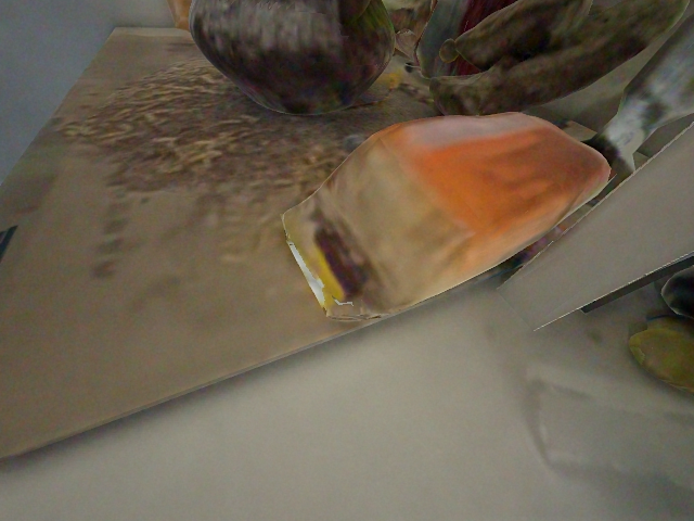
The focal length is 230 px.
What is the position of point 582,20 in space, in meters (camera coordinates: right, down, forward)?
(0.134, -0.137, 0.132)

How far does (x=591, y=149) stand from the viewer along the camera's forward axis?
0.07 meters

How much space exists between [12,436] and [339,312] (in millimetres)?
81

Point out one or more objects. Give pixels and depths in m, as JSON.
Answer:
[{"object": "orange packet", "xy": [387, 246], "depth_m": 0.066}]

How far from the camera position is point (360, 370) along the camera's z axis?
2.82 inches

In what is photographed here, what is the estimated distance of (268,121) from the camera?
147 mm

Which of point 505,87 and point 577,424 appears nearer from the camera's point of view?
point 577,424

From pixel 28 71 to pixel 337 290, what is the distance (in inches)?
18.19

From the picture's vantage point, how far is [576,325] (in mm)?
86

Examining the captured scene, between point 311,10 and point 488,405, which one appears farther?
point 311,10

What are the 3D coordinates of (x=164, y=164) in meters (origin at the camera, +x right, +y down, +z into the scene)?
(-0.091, -0.048, 0.116)

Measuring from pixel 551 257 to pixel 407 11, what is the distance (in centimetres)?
31.3

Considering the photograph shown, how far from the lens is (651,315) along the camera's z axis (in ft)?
0.30

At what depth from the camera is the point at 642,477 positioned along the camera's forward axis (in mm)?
61

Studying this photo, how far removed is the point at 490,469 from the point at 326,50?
0.551 ft

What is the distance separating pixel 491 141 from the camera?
0.07 meters

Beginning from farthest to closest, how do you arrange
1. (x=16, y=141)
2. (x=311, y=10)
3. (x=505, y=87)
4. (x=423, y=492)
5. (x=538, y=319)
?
(x=16, y=141) > (x=505, y=87) > (x=311, y=10) > (x=538, y=319) > (x=423, y=492)

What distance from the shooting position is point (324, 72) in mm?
118
